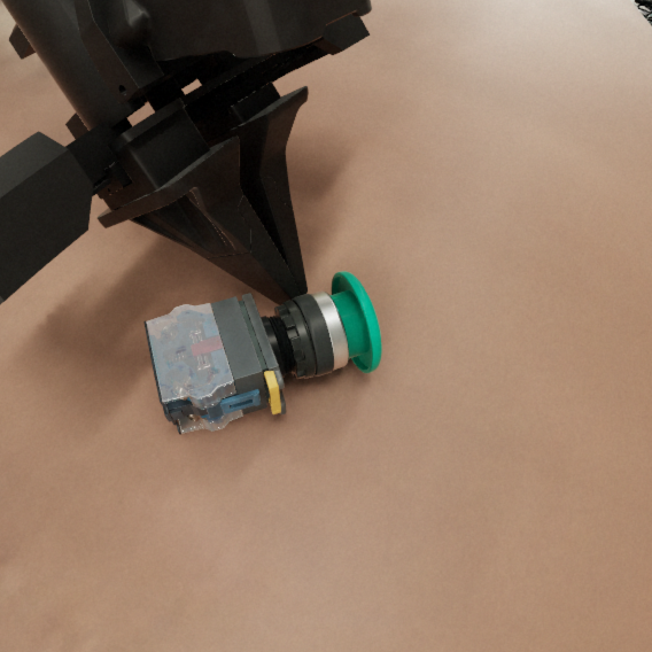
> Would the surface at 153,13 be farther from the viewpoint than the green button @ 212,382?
No.
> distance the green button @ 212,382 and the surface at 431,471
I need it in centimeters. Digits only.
8.5
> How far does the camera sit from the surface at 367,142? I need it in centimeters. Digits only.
28.2
